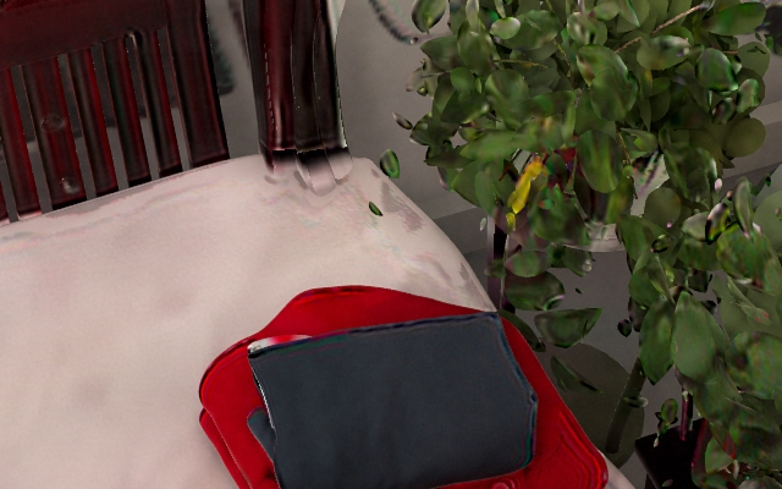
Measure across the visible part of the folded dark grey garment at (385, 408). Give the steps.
Real size ≈ 31.7 cm
Edges: (248, 425), (533, 390)
Apparent size = √((533 - 248)² + (425 - 390)²) = 287 px
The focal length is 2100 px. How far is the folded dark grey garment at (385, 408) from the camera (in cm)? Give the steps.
Distance = focal length × real size / apparent size = 2100 × 31.7 / 287 = 232.0 cm
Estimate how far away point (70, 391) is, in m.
2.509
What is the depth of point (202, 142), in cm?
276.1
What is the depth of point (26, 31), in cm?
260.8
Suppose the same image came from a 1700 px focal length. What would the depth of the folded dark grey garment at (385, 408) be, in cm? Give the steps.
Distance = focal length × real size / apparent size = 1700 × 31.7 / 287 = 187.8 cm
